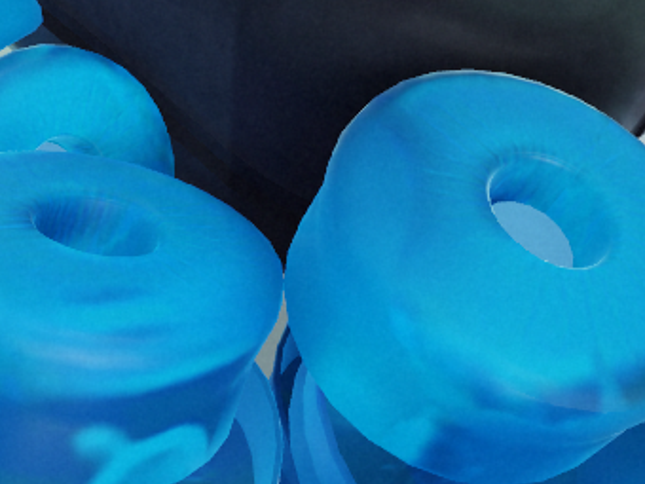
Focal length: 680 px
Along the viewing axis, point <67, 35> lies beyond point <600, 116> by 5.3 cm.
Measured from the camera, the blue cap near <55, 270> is 7.2 cm away.
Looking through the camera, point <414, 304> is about 6.8 cm away.
